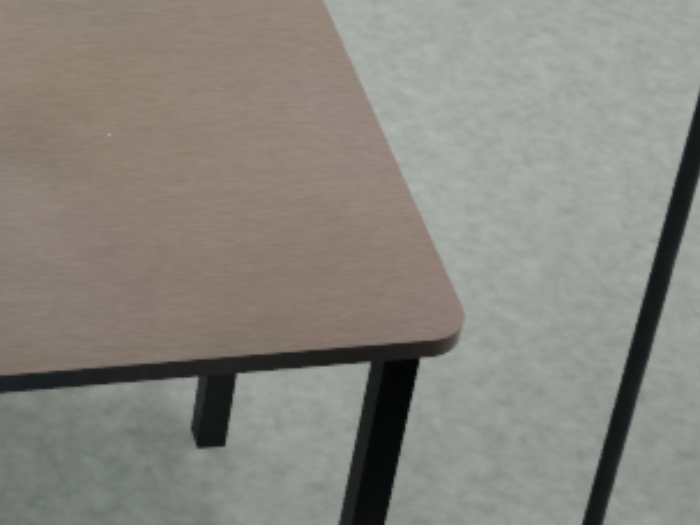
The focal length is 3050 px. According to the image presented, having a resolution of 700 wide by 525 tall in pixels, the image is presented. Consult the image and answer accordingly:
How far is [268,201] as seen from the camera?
11.030 feet

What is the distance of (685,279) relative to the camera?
14.916 ft

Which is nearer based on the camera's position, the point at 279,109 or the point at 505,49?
the point at 279,109

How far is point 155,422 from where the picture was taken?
4147mm

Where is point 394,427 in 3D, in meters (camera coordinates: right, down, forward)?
(0.049, 0.181, 3.350)

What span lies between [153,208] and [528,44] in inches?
68.01

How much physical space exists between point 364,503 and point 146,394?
0.83 m

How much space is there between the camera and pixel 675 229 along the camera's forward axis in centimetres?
287.4

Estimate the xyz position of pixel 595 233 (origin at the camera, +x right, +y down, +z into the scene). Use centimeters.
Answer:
(36.8, -4.3, 460.0)

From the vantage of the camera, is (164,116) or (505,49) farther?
(505,49)

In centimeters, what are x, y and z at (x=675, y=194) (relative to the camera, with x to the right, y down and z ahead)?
(30.3, -6.3, 285.3)

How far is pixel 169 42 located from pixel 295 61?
0.491 feet

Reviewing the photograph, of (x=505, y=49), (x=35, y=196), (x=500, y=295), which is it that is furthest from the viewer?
(x=505, y=49)

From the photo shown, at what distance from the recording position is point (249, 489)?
13.367ft

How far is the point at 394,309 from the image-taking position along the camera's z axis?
325.2 centimetres

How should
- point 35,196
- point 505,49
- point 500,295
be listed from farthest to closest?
point 505,49, point 500,295, point 35,196

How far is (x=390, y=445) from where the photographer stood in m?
3.37

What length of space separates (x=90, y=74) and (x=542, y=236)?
124.5 cm

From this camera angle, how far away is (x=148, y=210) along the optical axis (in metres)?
3.32

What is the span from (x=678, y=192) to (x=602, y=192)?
1834 millimetres

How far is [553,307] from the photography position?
4.45 meters

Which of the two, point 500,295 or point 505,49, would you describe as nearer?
point 500,295

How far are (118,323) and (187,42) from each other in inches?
20.13
